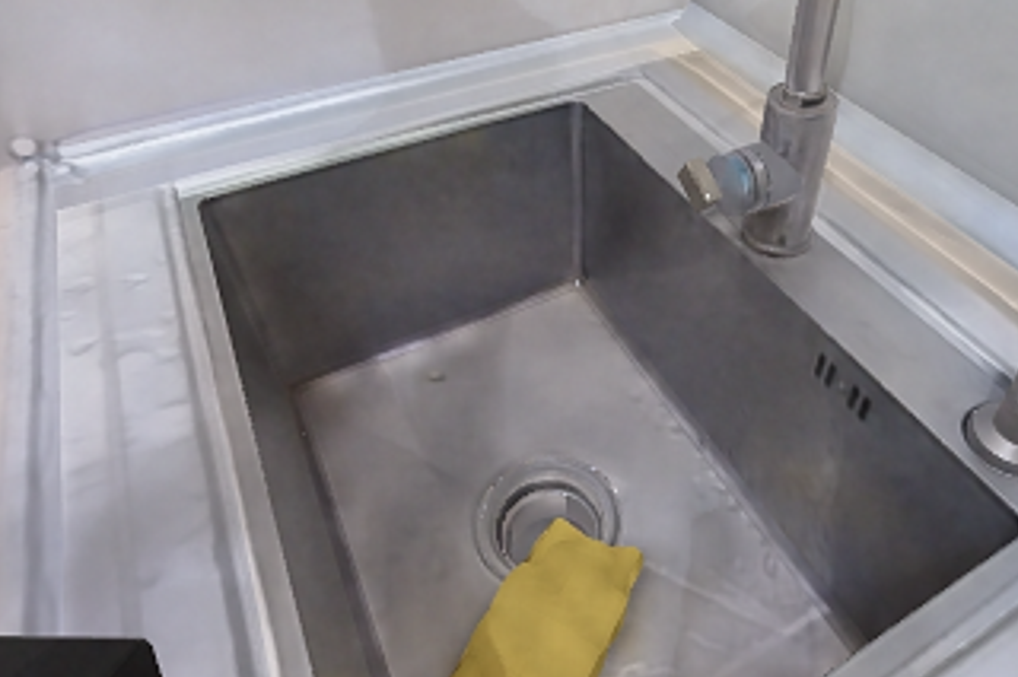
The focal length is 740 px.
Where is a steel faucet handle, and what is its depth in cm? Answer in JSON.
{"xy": [730, 176], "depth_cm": 44.4}
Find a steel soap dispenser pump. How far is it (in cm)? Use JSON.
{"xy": [1010, 427], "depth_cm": 36.7}
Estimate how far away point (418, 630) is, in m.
0.511
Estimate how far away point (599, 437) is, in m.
0.638
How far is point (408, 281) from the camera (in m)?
0.663
